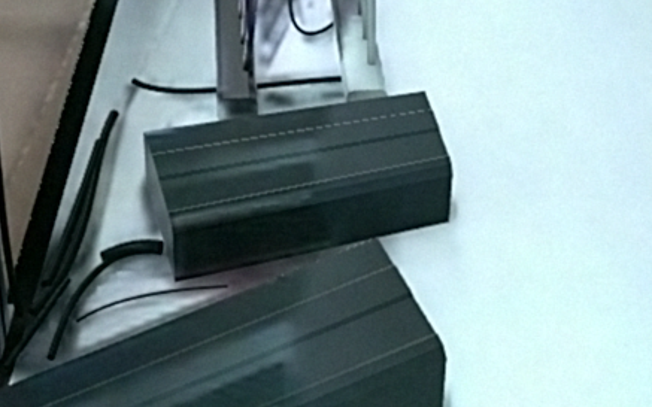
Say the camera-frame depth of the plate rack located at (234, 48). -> 139 centimetres.
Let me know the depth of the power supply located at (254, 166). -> The power supply located at (254, 166) sits about 120 centimetres away.
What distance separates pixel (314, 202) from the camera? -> Its depth is about 118 centimetres.
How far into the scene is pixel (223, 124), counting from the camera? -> About 125 centimetres.
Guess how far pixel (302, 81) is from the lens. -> The camera is 139 centimetres from pixel (302, 81).
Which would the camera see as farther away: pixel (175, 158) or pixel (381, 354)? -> Pixel (175, 158), it's more distant.
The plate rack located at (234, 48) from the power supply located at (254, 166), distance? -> 22 centimetres or so.
